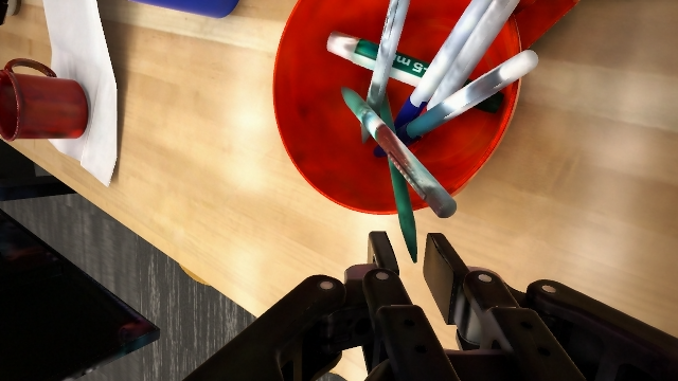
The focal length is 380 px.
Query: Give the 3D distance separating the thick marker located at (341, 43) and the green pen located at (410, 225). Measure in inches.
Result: 5.0 in
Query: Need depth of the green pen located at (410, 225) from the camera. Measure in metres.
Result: 0.172 m
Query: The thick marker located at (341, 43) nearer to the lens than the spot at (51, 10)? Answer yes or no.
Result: Yes
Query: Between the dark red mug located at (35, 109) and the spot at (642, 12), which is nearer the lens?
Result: The spot at (642, 12)
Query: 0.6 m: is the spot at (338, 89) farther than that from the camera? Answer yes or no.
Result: No
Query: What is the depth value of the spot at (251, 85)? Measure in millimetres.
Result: 350 mm
